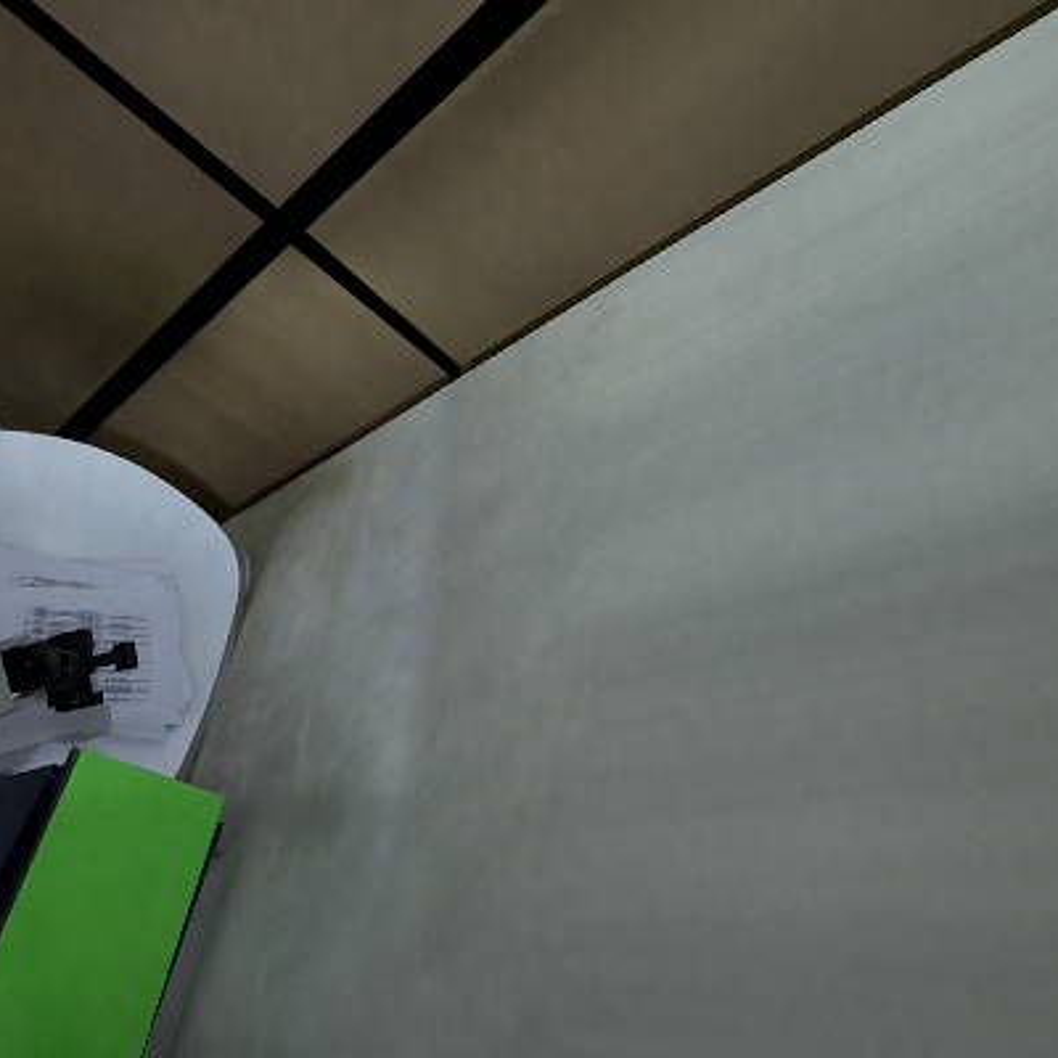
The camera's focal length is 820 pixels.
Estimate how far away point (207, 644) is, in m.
1.529
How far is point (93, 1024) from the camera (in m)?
0.978
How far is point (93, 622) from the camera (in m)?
1.378
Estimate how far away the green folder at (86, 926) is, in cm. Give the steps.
True size ≈ 21.9 cm
Endpoints: (8, 900), (171, 956)
Apparent size = √((171 - 8)² + (956 - 900)²) = 172 px
Distance = focal length × true size / apparent size = 820 × 21.9 / 172 = 104.4 cm
